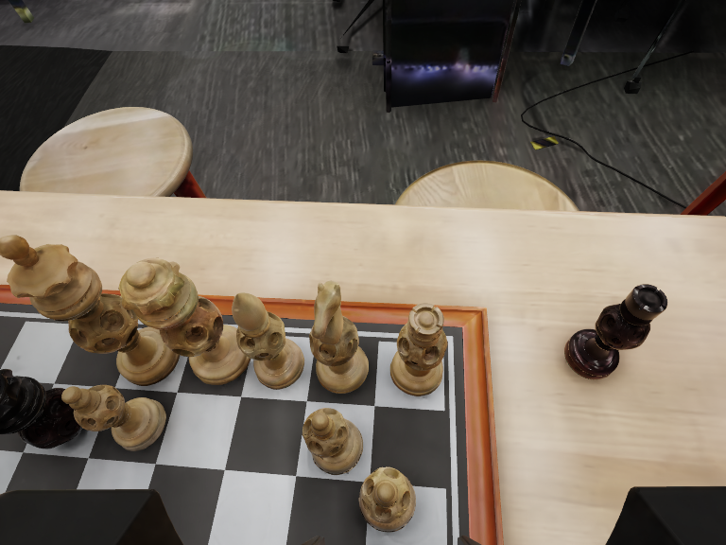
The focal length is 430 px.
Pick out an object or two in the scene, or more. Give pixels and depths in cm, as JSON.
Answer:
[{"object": "light knight", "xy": [329, 324], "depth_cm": 19.7}, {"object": "light pawn", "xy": [397, 504], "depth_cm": 17.3}, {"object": "tall light king", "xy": [93, 331], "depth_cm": 20.8}, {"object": "light bishop", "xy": [274, 349], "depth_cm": 21.4}]

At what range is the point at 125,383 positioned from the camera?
260mm

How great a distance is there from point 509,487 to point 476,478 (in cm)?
2.8

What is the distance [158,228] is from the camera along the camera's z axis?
1.140 ft

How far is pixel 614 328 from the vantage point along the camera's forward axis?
0.225 metres

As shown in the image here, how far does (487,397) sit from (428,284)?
0.091 meters

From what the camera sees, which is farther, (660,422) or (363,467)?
(660,422)

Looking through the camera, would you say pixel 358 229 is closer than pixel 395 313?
No

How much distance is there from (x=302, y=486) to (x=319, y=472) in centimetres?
1.1

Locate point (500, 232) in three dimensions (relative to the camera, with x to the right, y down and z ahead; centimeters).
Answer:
(10.6, -3.1, 32.7)

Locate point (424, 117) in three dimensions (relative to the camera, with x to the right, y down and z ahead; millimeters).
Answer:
(271, -677, 1866)

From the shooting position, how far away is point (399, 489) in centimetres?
17.5

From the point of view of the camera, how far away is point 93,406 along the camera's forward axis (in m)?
0.199

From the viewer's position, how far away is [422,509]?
216 mm

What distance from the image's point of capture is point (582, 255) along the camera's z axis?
1.023 feet

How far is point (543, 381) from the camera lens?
266 mm

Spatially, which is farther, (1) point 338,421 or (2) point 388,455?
(2) point 388,455

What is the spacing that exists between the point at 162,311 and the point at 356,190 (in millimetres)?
1528
